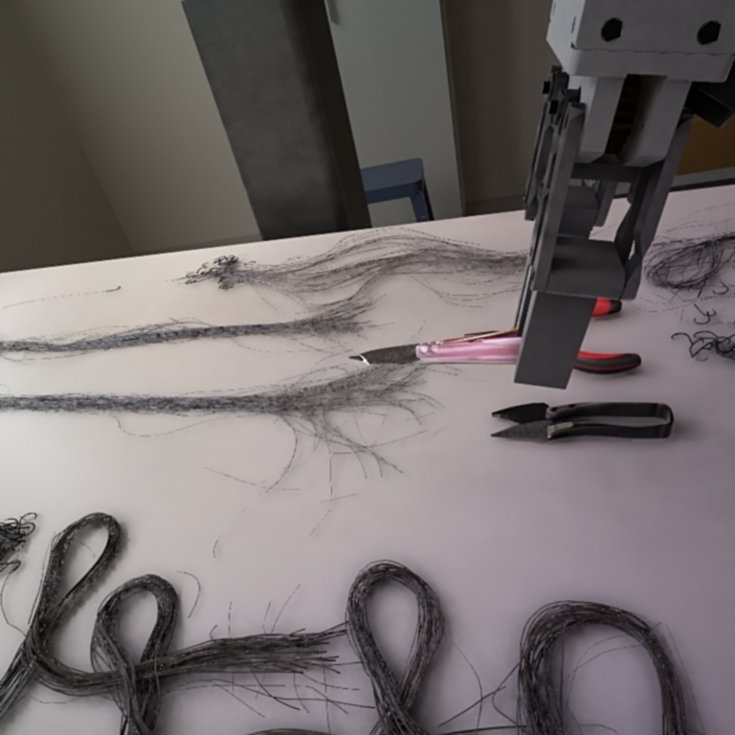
The distance between the lens and pixel (x=734, y=35) is 12.9 centimetres.
Seen from the camera, the pink thread snips near (x=455, y=349) lies at a depth of 24.9 centimetres.
The distance from the camera to pixel (x=433, y=348) is 25.2 centimetres.
In camera coordinates, pixel (x=245, y=253) has a depth of 68.9 centimetres.
Of pixel (x=401, y=581) and pixel (x=368, y=319), the one nearer the lens is pixel (x=401, y=581).
Relative to the camera, pixel (x=704, y=499) sits at a depth of 26.1 centimetres.
